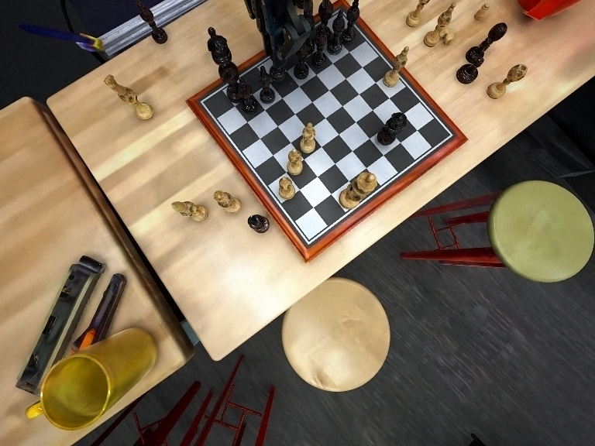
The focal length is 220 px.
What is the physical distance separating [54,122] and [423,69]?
749 millimetres

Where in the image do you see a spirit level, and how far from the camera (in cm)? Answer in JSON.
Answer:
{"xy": [67, 313], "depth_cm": 36.1}

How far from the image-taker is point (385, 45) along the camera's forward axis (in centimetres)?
43.8

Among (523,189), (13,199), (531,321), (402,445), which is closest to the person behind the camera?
(13,199)

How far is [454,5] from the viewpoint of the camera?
37.2cm

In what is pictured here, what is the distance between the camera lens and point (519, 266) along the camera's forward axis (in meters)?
0.697

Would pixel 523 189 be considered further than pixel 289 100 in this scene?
Yes

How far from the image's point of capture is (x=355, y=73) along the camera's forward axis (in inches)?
16.11

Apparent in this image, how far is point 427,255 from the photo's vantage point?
43.32 inches

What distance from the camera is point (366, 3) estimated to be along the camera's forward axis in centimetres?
44.9

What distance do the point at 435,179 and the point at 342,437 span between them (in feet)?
5.118

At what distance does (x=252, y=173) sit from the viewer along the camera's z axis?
386 mm

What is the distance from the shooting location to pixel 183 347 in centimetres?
37.9

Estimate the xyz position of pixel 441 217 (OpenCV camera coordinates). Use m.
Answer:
(0.923, -0.037, 1.401)

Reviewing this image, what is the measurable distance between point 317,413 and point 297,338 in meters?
0.966

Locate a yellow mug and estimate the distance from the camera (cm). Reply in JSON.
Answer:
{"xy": [68, 403], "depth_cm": 28.6}

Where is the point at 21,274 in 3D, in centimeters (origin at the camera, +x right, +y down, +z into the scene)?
(-48.5, 9.0, 38.3)

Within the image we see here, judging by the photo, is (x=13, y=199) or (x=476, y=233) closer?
(x=13, y=199)

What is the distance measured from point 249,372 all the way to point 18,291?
3.946 ft
